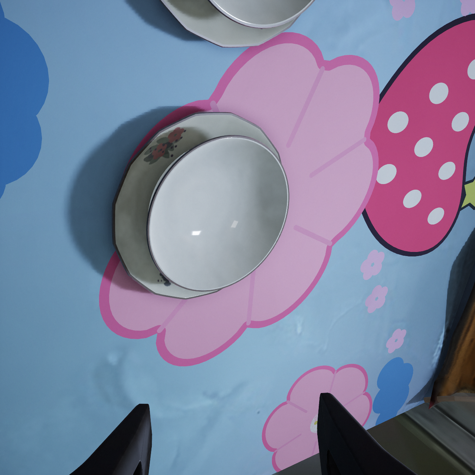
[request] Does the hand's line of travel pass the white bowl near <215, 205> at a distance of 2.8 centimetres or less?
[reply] yes
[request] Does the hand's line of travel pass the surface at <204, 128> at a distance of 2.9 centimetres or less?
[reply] no
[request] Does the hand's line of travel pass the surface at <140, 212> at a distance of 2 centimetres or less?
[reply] no
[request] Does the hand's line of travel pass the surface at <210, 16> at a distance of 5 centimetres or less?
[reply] no
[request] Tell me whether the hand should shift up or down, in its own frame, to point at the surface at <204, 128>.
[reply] Move the gripper up.
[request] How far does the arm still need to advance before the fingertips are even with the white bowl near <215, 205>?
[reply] 178 millimetres or so.
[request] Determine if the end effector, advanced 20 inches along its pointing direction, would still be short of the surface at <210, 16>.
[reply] no
